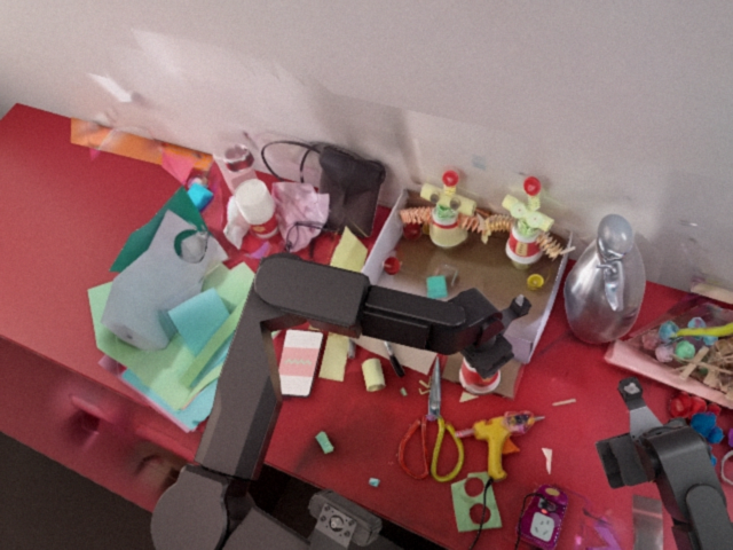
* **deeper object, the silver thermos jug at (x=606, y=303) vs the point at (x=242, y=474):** The silver thermos jug at (x=606, y=303).
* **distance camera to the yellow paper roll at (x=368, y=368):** 1.3 m.
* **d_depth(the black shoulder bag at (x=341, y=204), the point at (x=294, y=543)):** 0.6 m.
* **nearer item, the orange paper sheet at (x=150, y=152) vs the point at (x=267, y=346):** The point at (x=267, y=346).
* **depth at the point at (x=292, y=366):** 1.4 m.
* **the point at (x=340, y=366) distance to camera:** 1.4 m.
